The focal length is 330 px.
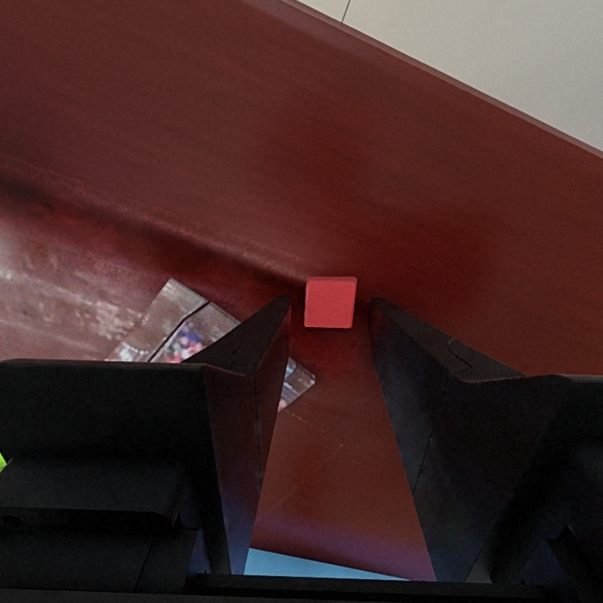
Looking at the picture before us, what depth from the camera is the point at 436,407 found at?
0.066 m

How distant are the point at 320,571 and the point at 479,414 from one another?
160mm

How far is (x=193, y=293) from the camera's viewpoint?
0.111 m

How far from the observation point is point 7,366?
37 mm

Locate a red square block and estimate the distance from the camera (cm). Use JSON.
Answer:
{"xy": [320, 304], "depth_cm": 11.0}

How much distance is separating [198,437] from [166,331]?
0.082 m

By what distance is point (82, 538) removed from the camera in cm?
3.9

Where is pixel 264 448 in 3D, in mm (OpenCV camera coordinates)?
(-9, 35, 78)

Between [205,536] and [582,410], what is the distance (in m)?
0.056

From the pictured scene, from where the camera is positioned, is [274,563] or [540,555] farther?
[274,563]

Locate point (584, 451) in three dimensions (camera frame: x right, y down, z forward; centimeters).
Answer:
(3.4, 1.8, 4.0)

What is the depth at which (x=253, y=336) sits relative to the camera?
75 millimetres

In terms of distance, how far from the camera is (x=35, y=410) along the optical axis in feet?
0.132

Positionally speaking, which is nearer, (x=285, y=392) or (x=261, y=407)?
(x=261, y=407)

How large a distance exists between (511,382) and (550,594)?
0.082 feet

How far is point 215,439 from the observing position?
4.4cm

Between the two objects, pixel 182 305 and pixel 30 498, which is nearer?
pixel 30 498

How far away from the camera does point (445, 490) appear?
64 millimetres
